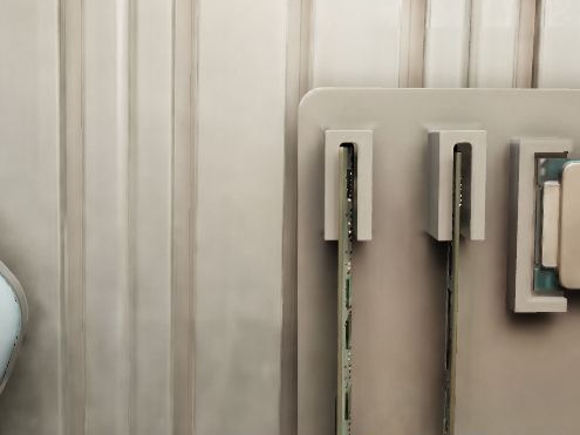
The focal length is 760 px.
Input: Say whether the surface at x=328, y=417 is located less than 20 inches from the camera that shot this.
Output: yes
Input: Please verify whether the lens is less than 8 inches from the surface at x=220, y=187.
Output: no
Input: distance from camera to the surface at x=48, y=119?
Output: 10.7 inches
